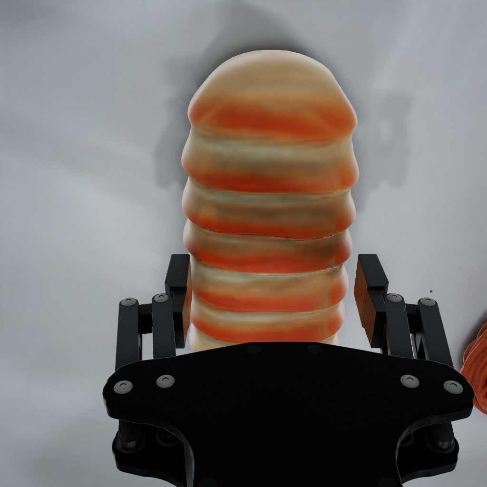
**Question:** What left-right shift would put the TCP in line with point <208, 25>, in cm?
**Answer:** left 2.3 centimetres

**Question:** Move the jaws to point at point <95, 35>: how far each way, in cm?
**Answer:** left 6.3 centimetres, up 7.6 centimetres

**Question:** How far is point <208, 25> displaced vertically from the end effector's aim, in the end effector frame, in cm?
**Answer:** up 7.9 centimetres

**Question:** you're the gripper. is point <435, 224> less than 10 centimetres from your fingertips?
**Answer:** yes

**Question:** How far forward of the tool tip is point <208, 25>, along the tool axis, in cm?
**Answer:** ~4.1 centimetres

**Question:** How far must I push the gripper forward so the fingertips line up with point <95, 35>, in cm?
**Answer:** ~4.1 centimetres

